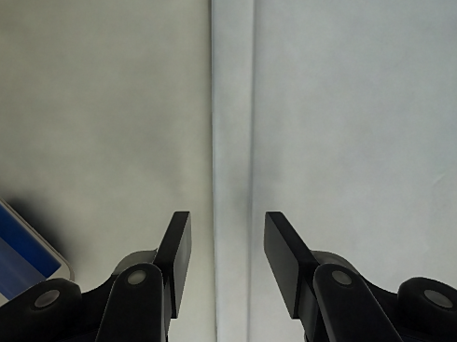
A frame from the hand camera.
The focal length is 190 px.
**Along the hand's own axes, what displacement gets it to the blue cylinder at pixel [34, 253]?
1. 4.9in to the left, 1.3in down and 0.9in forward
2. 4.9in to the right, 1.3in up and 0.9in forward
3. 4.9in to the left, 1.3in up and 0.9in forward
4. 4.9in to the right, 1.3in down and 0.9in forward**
1

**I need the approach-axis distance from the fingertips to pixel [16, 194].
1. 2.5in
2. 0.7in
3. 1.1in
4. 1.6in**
4

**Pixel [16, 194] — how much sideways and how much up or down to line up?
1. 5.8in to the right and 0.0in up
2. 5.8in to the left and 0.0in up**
2

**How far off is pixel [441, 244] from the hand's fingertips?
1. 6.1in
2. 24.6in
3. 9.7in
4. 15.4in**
1

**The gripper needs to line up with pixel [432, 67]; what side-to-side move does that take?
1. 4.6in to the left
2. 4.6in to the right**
2

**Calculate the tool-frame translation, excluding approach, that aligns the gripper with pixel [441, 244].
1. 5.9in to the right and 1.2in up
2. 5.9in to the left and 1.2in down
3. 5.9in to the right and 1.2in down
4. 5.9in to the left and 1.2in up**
3

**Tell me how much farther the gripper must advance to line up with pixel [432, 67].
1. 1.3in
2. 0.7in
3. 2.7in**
1

